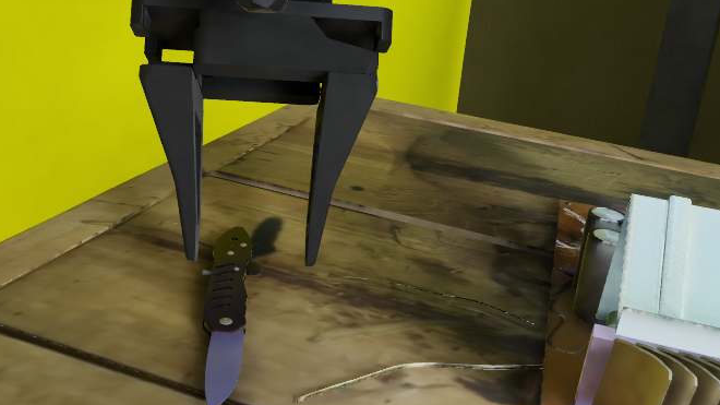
What distance separates the dark folding knife at column 228, row 305 from the camera? Tell me briefly.
=> Roughly 35.3 cm.
What distance separates the spot at pixel column 562, row 397 from the camera? Tell me briefly.
=> Roughly 32.3 cm.
What distance separates the spot at pixel column 193, row 165 from the camera? Tell me briefly.
=> Roughly 34.4 cm.
What distance separates the spot at pixel column 213, row 358 from the camera? Tell me briefly.
=> Roughly 31.8 cm.
What distance separates the spot at pixel column 319, row 145 from the camera? Tell me briefly.
=> Roughly 34.6 cm.
